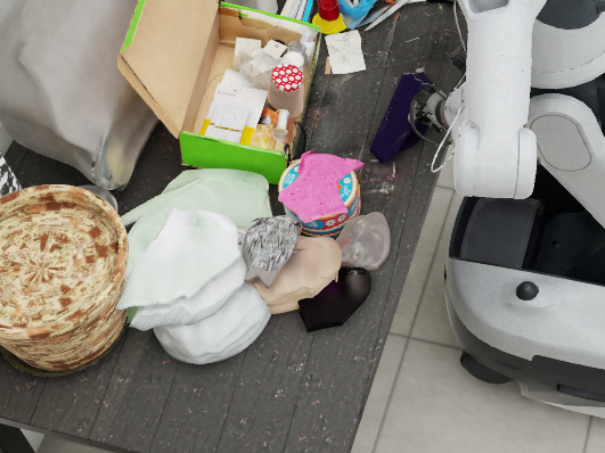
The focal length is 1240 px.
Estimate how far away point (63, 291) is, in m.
1.957
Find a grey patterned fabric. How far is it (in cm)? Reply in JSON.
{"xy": [275, 247], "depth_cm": 206.5}
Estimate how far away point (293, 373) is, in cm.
204.3
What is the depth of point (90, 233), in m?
2.019
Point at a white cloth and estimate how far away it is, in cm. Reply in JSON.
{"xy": [199, 250], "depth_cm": 202.6}
